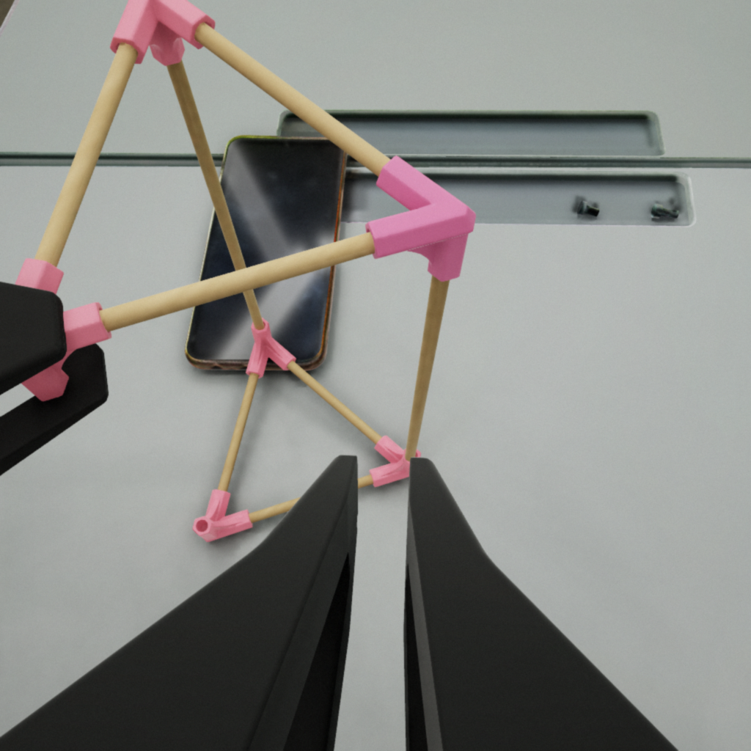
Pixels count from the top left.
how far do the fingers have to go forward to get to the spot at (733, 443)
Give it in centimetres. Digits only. 21.7
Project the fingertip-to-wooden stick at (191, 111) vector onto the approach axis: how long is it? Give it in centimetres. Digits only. 14.8
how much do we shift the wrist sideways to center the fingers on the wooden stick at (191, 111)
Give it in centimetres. 6.7 to the left
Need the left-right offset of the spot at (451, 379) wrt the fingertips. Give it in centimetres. 2.5 to the right
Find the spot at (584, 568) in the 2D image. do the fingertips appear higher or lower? Higher
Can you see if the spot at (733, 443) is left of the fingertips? No
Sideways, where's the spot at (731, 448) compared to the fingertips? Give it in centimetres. 16.4 to the right
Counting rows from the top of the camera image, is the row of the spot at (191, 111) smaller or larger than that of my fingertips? Smaller
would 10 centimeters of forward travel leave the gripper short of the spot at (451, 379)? Yes
